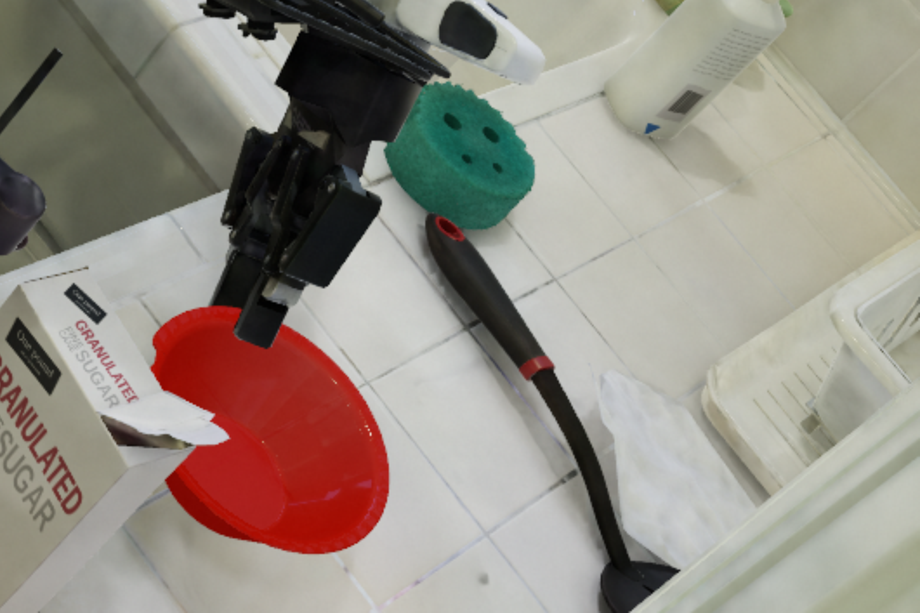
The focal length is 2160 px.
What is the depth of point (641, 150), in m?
1.603
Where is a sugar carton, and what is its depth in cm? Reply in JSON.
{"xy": [2, 461], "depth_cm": 92.7}
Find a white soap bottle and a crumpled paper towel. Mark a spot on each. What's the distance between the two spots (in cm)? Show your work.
White soap bottle: at (710, 54), depth ≈ 155.8 cm
Crumpled paper towel: at (655, 461), depth ≈ 134.1 cm
Difference in the image plane ≈ 27.5 cm
Depth difference = 155.8 − 134.1 = 21.7 cm
Straight-line distance = √(difference in the image plane² + depth difference²) = √(27.5² + 21.7²) = 35.0 cm
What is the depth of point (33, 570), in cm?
92.2
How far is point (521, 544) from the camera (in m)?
1.246
